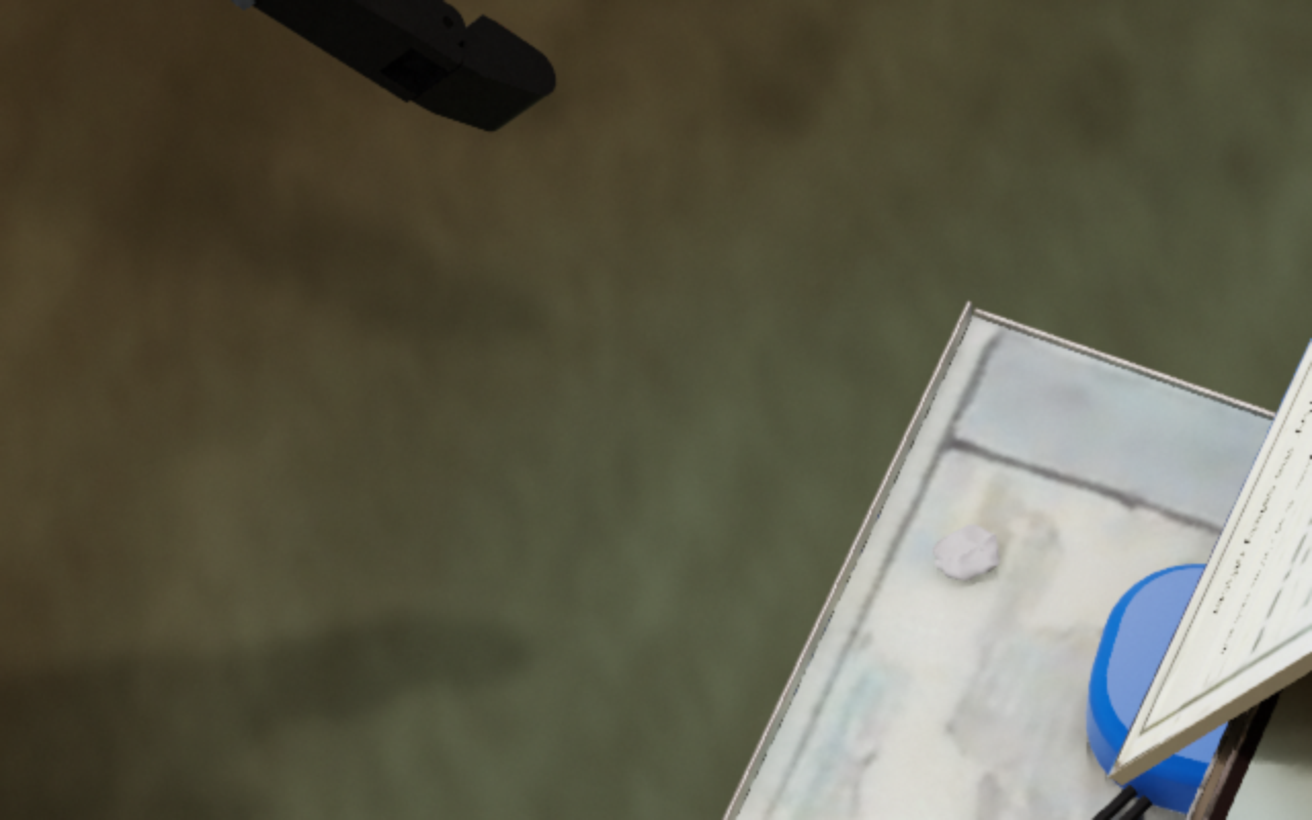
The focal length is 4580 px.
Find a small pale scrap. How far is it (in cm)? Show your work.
Position in the image: (960, 556)
Endpoints: (939, 567), (995, 539)
Span in pixels = √((995 - 939)² + (567 - 539)²) = 63 px
Real span ≈ 2.0 cm
Depth = focal length × real span / span in pixels = 4580 × 2.0 / 63 = 145.4 cm
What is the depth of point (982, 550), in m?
1.415
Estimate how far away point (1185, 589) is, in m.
1.376
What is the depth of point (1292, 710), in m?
0.788
